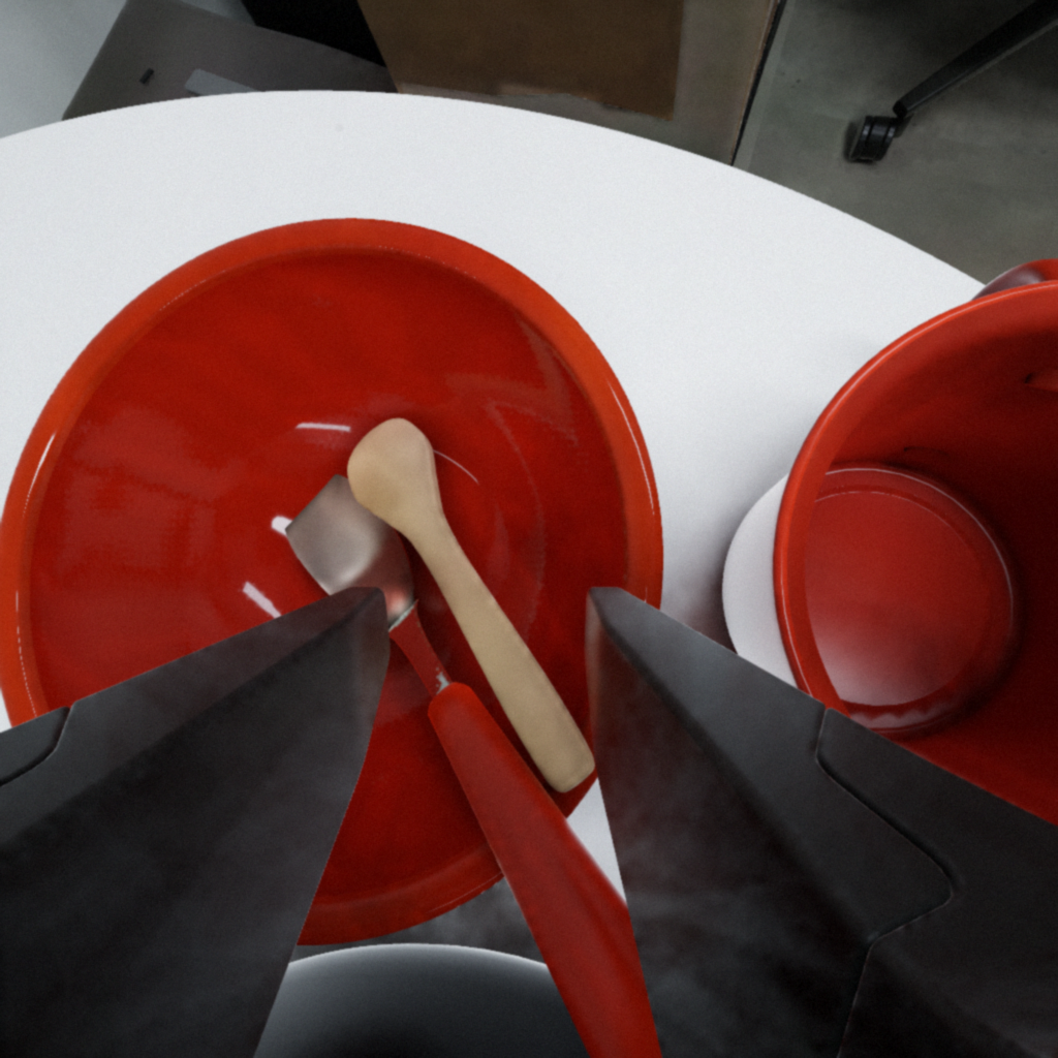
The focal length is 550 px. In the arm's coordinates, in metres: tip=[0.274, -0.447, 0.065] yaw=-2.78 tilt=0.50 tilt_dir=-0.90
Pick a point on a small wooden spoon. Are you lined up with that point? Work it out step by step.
Small wooden spoon: at (382, 481)
Going straight down, the gripper lands at: (553, 616)
Error right in the image ≈ -0.049 m
Error up in the image ≈ 0.039 m
Image right, in the arm's axes = (cos(yaw), sin(yaw)) = (cos(-2.78), sin(-2.78)) = (-0.935, -0.354)
Image up, in the arm's axes = (-sin(yaw), cos(yaw)) = (0.354, -0.935)
Move = error right * image right + error up * image up = -0.049 * (-0.935, -0.354) + 0.039 * (0.354, -0.935) = (0.060, -0.019) m
Goal = tip + move = (0.274, -0.447) + (0.060, -0.019) = (0.334, -0.466) m
Length of the move = sqrt(0.060^2 + (-0.019)^2) = 0.063 m
Lined up (within 0.02 m)? 0.063 >= 0.02, so no
